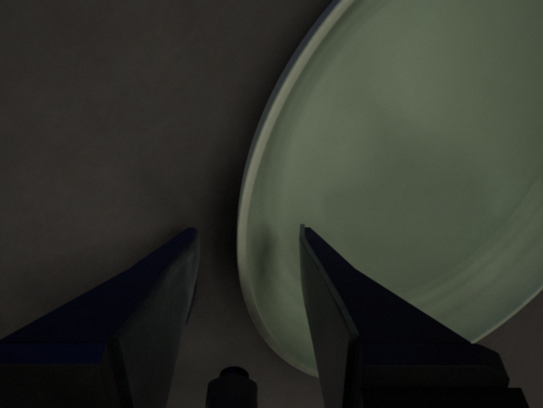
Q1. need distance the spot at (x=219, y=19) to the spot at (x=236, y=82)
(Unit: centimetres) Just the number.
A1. 2.0

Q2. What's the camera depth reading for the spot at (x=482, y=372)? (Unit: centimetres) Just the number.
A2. 9.8

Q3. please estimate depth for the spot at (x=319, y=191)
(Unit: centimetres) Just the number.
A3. 20.3

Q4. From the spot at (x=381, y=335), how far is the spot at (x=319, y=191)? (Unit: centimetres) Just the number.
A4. 10.3

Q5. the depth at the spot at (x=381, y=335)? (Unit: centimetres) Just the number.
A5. 10.4

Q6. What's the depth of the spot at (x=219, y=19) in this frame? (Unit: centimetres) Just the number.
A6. 15.7

